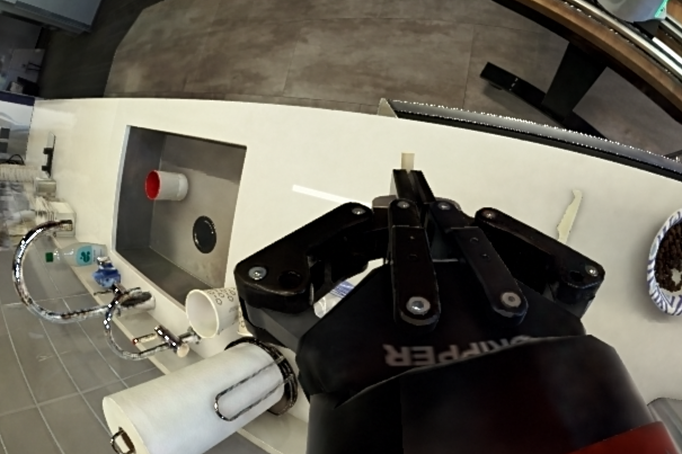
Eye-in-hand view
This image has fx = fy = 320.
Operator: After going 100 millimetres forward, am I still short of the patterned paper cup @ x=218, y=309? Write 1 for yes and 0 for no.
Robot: 1
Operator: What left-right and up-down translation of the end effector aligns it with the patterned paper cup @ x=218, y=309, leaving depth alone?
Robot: left: 246 millimetres / down: 312 millimetres
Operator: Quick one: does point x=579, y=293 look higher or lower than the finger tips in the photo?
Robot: lower
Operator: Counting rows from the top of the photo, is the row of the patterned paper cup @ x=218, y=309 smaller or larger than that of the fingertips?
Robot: larger
